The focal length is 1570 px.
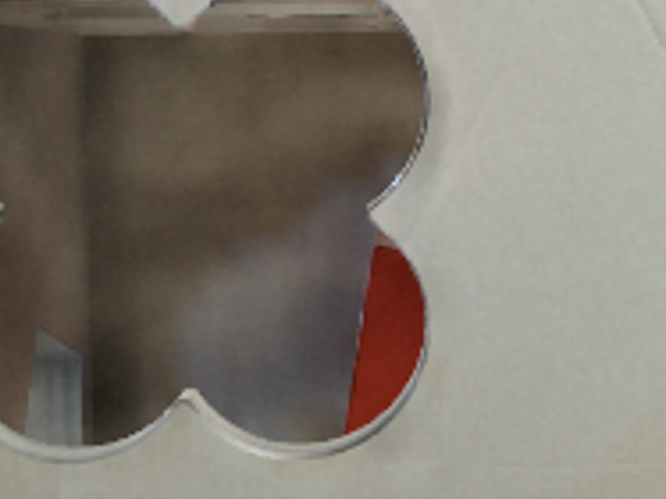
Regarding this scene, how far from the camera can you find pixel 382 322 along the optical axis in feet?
0.61

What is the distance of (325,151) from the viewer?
0.794 ft

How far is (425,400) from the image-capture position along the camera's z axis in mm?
127

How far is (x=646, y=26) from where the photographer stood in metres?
0.12

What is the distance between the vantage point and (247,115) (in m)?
0.24

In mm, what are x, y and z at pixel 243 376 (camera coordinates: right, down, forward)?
(-13, 19, 246)

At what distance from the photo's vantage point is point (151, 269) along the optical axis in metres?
0.24

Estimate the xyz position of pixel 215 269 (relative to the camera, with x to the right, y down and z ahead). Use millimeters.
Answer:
(-18, 3, 245)

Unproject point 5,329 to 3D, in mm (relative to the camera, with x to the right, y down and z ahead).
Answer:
(-39, 9, 194)

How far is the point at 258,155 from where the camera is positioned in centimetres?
24.2

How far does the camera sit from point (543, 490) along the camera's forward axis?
0.13 metres

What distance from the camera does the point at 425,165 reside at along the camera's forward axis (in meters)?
0.12
